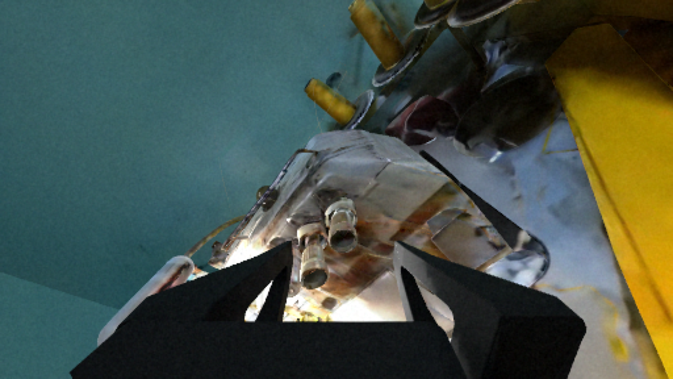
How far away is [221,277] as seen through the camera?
70 mm

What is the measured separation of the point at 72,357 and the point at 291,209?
0.877 metres

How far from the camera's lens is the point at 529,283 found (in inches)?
7.86

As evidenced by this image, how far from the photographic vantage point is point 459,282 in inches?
2.58

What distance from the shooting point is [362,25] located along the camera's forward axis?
1.147ft

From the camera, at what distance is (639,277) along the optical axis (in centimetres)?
15.2

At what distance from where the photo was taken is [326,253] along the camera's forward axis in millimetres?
199

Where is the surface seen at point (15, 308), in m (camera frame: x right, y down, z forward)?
(-0.830, 0.307, 0.601)

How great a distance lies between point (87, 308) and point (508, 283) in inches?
41.60

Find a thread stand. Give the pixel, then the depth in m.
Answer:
(465, 16), 0.194 m

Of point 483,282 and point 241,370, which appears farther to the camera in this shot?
point 483,282

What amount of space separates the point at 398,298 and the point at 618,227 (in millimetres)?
171

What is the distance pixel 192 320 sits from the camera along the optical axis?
0.049 metres

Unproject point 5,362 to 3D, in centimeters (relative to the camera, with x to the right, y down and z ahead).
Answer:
(-76.0, 39.8, 53.5)

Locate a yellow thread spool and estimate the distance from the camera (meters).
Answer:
(321, 94), 0.406 meters

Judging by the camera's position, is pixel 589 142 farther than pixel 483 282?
Yes

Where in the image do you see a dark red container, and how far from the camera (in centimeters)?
(427, 121), 40.1 centimeters

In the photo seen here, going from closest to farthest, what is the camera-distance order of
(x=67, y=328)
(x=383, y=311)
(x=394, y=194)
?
(x=394, y=194), (x=383, y=311), (x=67, y=328)

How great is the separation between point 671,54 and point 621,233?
0.186 meters

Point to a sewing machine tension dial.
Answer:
(342,240)

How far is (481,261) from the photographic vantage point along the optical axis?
0.198 meters
